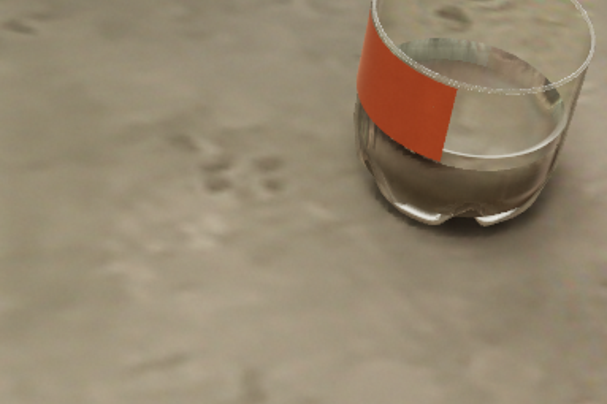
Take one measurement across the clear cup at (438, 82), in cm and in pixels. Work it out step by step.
Physical size ≈ 5.7 cm
Edges: (359, 57), (568, 125)
Size in pixels = sqrt((568 - 359)^2 + (125 - 57)^2) = 220 px
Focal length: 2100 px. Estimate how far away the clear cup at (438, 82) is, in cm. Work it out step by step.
Distance from the camera = focal length * physical size / size in pixels = 2100 * 5.7 / 220 = 54.4 cm
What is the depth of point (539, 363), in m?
0.531
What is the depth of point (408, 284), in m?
0.543
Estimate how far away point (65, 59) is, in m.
0.586
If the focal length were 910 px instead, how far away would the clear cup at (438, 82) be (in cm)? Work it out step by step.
Distance from the camera = focal length * physical size / size in pixels = 910 * 5.7 / 220 = 23.6 cm
